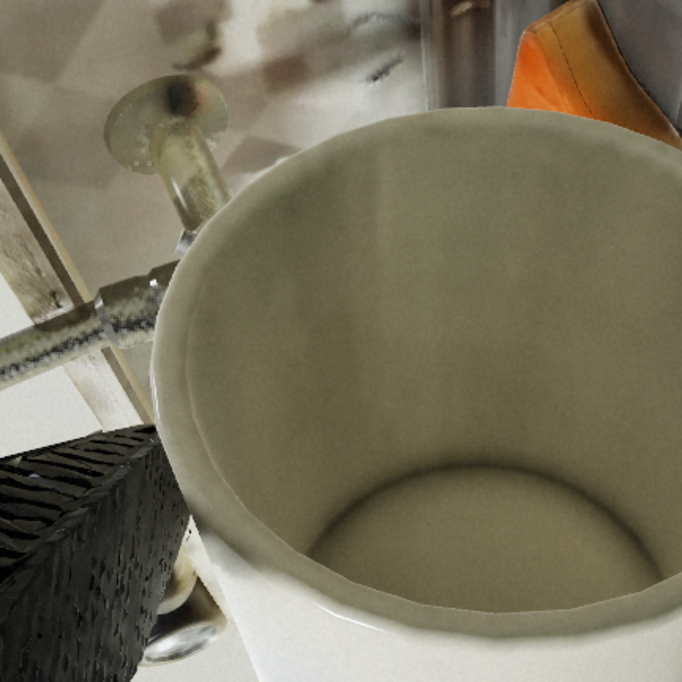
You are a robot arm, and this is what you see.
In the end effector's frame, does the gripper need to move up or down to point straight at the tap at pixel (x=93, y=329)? down
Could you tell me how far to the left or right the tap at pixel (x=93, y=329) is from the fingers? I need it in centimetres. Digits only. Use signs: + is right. -11.5
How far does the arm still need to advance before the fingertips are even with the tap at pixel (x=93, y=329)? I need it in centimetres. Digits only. 18.8
